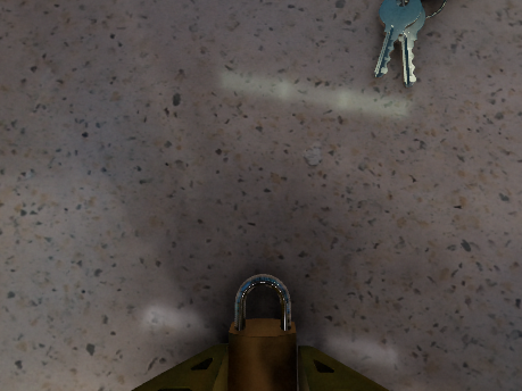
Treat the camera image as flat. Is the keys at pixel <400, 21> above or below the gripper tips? Above.
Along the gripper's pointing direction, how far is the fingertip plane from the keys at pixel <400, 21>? About 0.038 meters.
